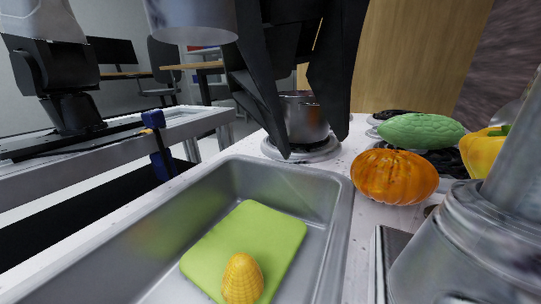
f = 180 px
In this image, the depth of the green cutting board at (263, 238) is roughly 8.1 inches.
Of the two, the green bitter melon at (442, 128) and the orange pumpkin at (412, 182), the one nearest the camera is the orange pumpkin.
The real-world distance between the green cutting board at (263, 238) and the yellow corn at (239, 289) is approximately 2.6 inches.
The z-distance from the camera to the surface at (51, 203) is 41.3 inches.
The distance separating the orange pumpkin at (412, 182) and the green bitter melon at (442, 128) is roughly 4.6 inches.
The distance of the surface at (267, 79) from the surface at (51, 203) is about 64.4 inches.
